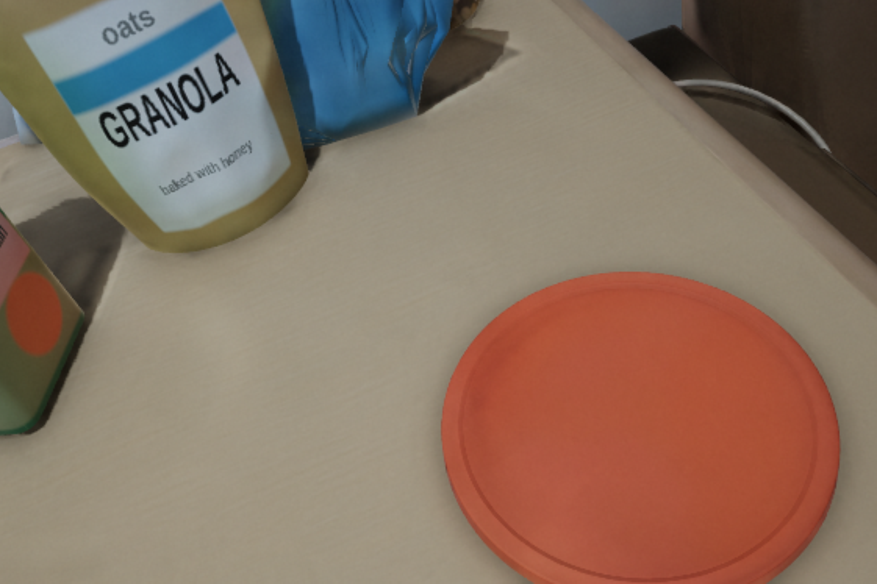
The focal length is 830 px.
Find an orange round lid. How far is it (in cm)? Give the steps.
Location: (610, 422)
Opposite edges: (440, 427), (839, 427)
Span in the image = 839 - 440 = 399 px
Physical span ≈ 15.6 cm
Depth = focal length × physical span / span in the image = 830 × 15.6 / 399 = 32.5 cm
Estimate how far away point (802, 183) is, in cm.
52.9
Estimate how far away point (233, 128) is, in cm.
44.6
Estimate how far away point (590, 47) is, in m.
0.536
